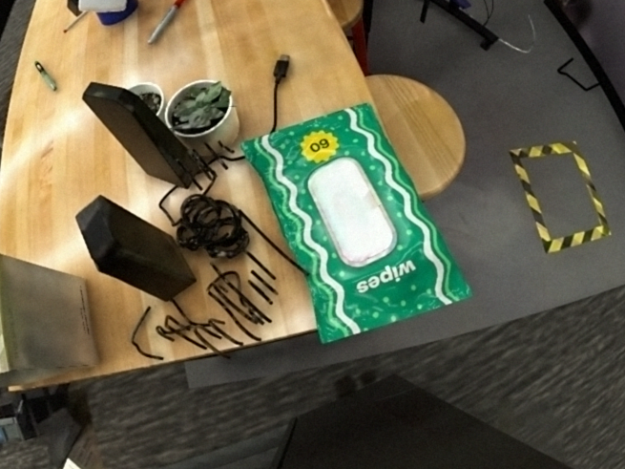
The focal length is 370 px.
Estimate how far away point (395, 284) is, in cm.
34.8
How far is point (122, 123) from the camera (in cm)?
30.3
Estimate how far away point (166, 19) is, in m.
0.470
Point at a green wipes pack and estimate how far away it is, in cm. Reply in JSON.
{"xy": [402, 253], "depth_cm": 34.2}
